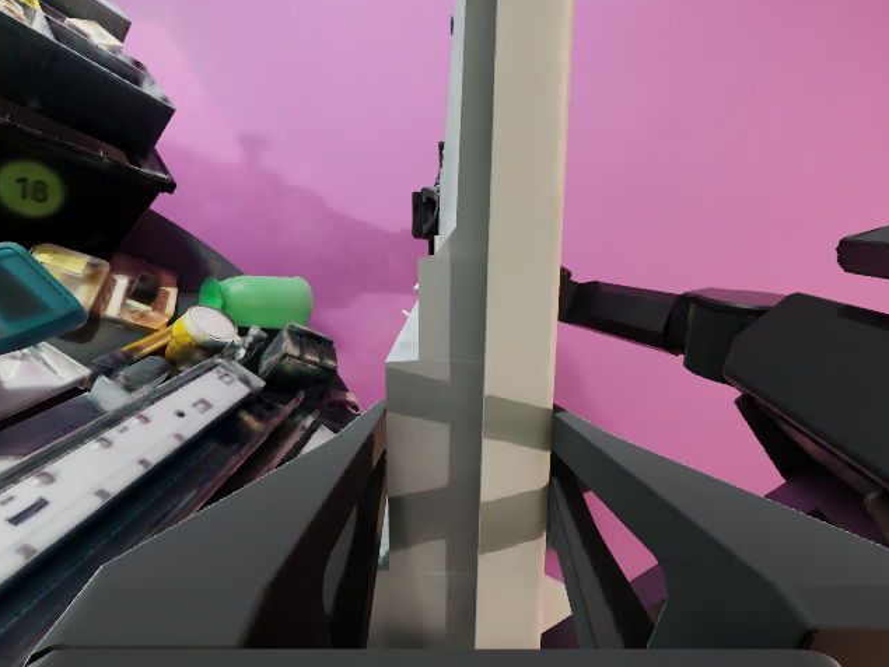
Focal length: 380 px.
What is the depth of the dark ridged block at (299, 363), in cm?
49.1
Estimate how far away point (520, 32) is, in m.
0.080
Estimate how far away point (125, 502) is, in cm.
26.0
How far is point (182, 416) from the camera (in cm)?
32.0
